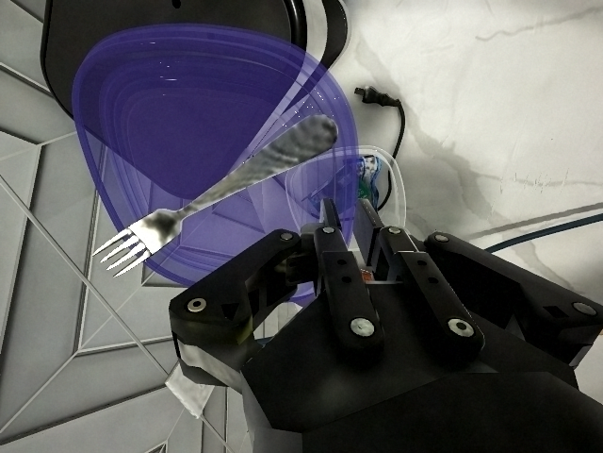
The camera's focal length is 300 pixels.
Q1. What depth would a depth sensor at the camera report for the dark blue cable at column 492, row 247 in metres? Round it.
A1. approx. 0.39 m

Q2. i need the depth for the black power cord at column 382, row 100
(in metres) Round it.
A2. approx. 0.37 m

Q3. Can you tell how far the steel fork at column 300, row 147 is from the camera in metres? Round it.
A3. approx. 0.15 m

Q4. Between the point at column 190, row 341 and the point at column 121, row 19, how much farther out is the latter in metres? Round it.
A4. approx. 0.09 m

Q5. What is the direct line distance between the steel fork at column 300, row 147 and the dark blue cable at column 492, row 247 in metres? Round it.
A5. approx. 0.36 m

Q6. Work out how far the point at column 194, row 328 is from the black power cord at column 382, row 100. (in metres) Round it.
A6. approx. 0.37 m

